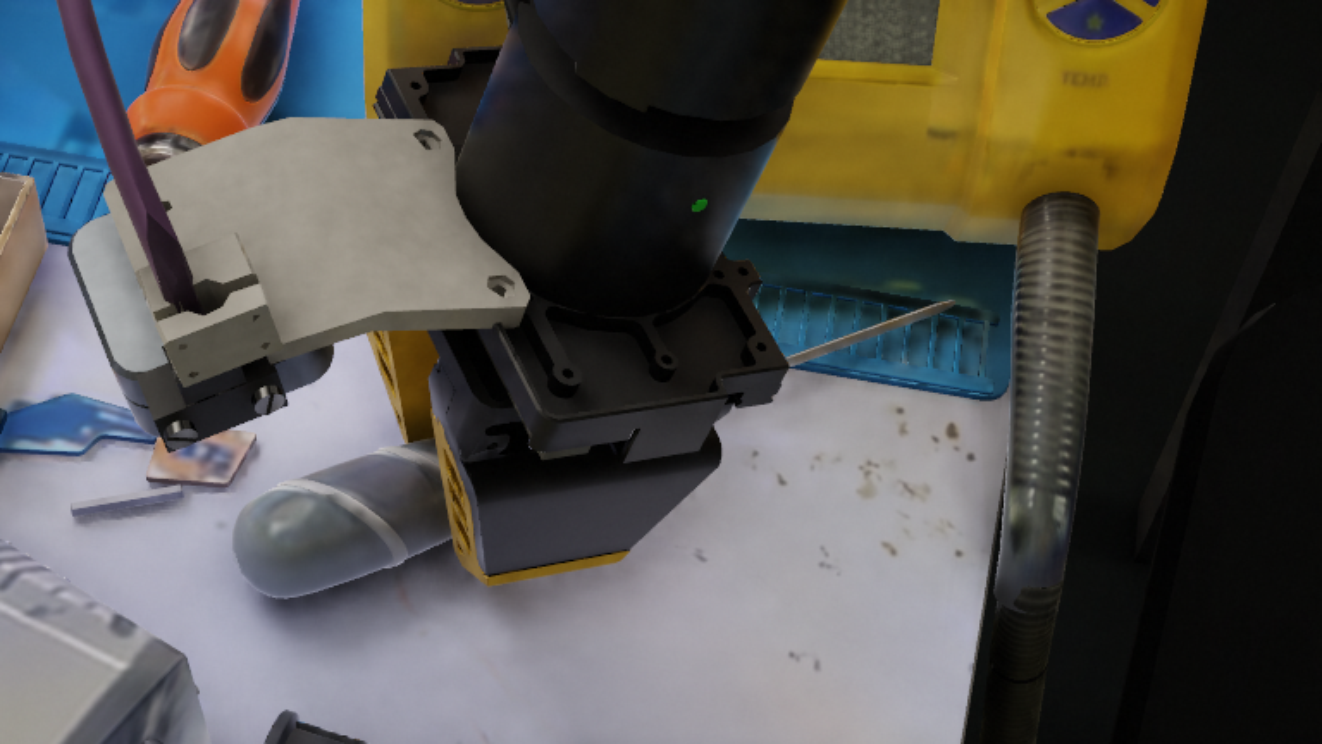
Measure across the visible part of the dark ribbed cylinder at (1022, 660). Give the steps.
True span ≈ 1.4 cm
Endpoints: (990, 655), (1048, 665)
Span in the image = sqrt((1048 - 990)^2 + (665 - 655)^2) = 59 px
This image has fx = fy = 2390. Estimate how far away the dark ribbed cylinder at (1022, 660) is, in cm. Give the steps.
Distance = focal length * true span / span in the image = 2390 * 1.4 / 59 = 56.7 cm
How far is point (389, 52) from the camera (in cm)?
54.5
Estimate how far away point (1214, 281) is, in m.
1.57
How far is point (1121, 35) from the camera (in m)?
0.54
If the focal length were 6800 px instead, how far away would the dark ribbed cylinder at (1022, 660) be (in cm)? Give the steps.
Distance = focal length * true span / span in the image = 6800 * 1.4 / 59 = 161.4 cm
